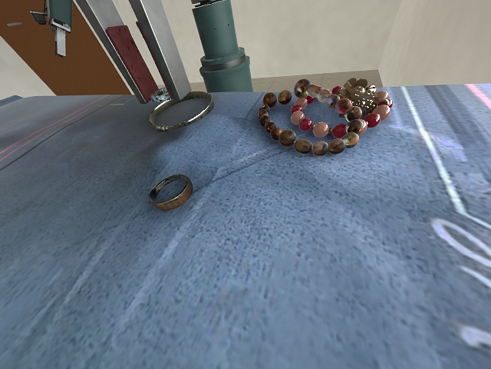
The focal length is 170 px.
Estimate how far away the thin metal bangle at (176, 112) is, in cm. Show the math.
Actual size ≈ 5.5 cm
Opposite edges: (150, 122), (213, 99)
Size in pixels = √((213 − 150)² + (122 − 99)²) = 67 px
Depth = focal length × actual size ÷ size in pixels = 170 × 5.5 ÷ 67 = 14.0 cm
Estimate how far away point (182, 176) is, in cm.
9.0
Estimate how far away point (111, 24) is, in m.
0.099
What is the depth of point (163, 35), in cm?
9.7
